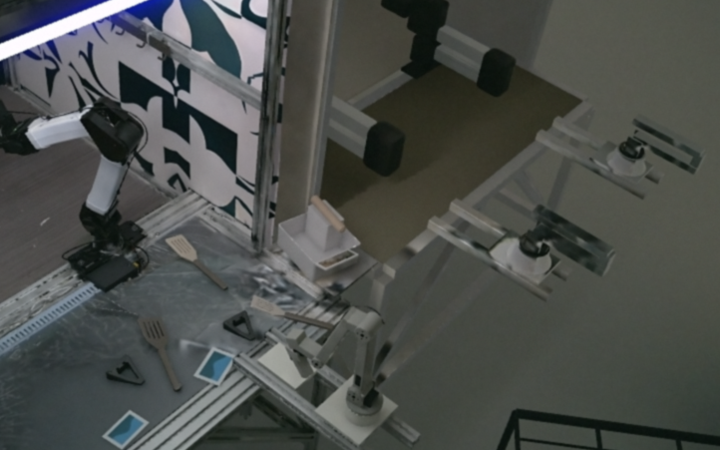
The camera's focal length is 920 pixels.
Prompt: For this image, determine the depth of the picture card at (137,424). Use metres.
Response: 2.00

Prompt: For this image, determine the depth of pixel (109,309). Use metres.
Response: 2.21

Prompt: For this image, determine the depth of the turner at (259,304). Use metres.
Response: 2.26

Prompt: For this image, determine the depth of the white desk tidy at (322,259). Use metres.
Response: 2.44

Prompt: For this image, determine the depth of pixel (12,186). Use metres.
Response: 2.50

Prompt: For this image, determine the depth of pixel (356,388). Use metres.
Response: 1.95

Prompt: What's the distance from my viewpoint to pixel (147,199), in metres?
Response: 2.53

